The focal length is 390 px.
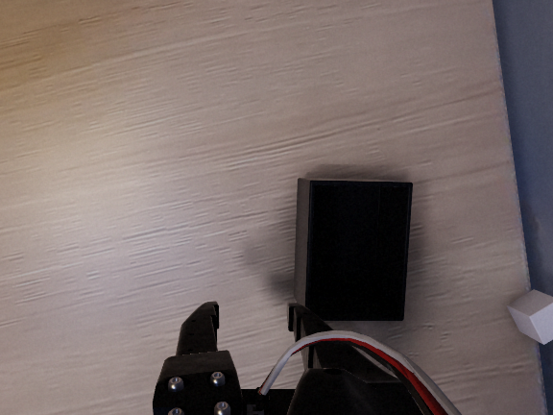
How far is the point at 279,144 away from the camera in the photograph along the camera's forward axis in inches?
8.70

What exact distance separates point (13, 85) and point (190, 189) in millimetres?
110

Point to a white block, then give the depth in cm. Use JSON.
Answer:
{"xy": [537, 319], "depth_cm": 22.9}

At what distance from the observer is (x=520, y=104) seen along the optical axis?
0.303 m

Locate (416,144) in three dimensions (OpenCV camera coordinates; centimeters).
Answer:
(8.0, -3.6, 23.0)

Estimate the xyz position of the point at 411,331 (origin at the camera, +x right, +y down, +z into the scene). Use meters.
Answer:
(0.081, 0.075, 0.242)

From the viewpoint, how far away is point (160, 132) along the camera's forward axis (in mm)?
213

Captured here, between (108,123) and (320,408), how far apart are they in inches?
7.26

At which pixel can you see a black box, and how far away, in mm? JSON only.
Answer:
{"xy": [345, 258], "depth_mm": 230}

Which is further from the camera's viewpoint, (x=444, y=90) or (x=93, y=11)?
(x=444, y=90)

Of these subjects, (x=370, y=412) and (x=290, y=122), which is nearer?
(x=370, y=412)

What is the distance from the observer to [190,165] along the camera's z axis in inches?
8.53

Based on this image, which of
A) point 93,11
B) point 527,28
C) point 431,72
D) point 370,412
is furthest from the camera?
point 527,28

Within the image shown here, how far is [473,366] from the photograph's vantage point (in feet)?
0.818

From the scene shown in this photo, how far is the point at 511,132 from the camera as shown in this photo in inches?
12.54

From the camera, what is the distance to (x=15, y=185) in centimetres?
20.7

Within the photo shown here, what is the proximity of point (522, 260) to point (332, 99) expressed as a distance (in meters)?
0.150

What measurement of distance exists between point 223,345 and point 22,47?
0.200 meters

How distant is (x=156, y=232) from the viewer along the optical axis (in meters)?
0.218
